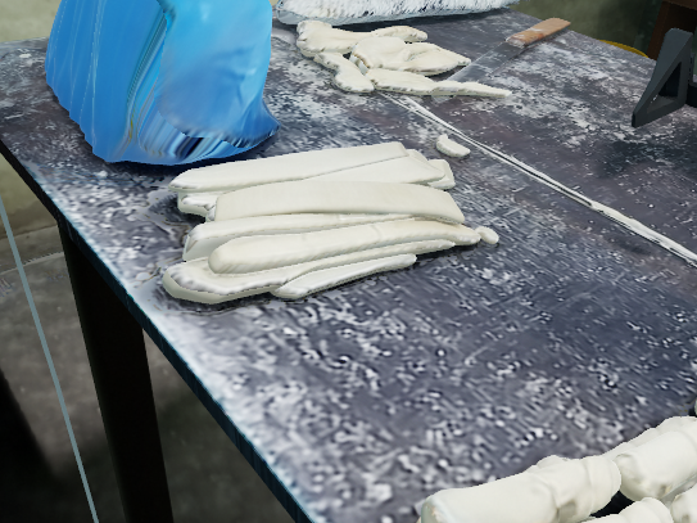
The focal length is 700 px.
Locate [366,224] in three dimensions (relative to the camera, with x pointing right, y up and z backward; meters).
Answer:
(0.012, 0.024, -0.458)

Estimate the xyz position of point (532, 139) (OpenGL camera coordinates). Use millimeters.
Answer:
(169, 112, -638)

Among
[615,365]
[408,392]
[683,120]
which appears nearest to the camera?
[408,392]

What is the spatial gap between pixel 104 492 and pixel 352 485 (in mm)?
1055

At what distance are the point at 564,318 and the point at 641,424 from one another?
8.7 centimetres

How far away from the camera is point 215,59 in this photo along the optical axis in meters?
0.494

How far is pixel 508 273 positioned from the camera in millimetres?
466

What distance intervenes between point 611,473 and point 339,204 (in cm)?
23.9

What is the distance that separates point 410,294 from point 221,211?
132 millimetres

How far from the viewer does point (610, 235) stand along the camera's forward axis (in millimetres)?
510

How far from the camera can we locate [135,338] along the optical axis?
2.728ft

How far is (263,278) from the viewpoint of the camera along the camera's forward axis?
42.3 centimetres

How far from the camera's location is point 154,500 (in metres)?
1.001

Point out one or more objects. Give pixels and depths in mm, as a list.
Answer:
- dough scrap (308, 37): 778 mm
- knife (492, 61): 791 mm

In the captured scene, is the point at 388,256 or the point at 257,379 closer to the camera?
the point at 257,379

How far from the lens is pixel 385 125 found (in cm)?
64.5

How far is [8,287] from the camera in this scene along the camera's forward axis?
66.38 inches

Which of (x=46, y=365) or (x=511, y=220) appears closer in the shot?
(x=511, y=220)
